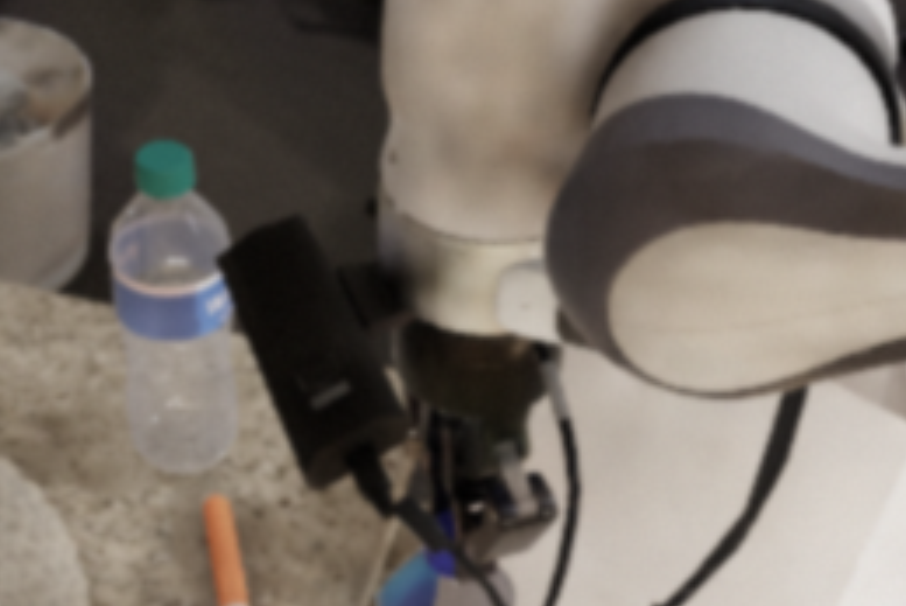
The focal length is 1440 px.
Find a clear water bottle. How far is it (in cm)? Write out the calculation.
Location: (183, 404)
Opposite edges: (122, 334), (230, 329)
Span in the image = √((230 - 122)² + (334 - 329)²) = 108 px
True span ≈ 5.8 cm
Depth = focal length · true span / span in the image = 1440 · 5.8 / 108 = 77.3 cm
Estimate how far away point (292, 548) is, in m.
0.812
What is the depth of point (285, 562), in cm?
80.5
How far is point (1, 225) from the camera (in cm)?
229.0
